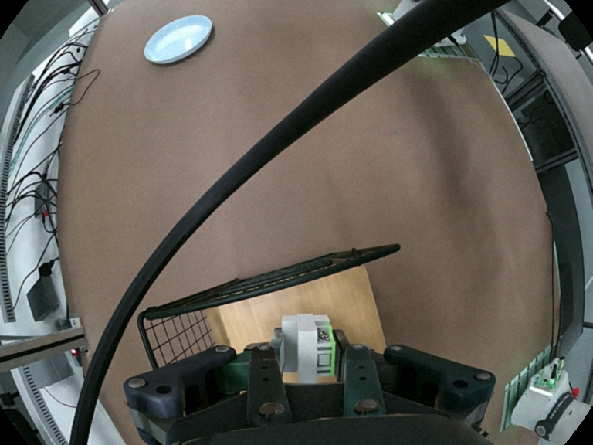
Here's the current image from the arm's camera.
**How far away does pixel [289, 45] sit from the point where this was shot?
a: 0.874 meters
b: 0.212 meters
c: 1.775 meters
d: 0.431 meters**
d

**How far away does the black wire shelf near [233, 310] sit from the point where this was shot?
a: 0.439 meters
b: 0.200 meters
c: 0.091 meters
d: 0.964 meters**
b

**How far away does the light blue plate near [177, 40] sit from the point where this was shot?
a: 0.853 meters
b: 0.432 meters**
b

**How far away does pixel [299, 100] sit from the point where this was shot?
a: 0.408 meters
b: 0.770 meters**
a

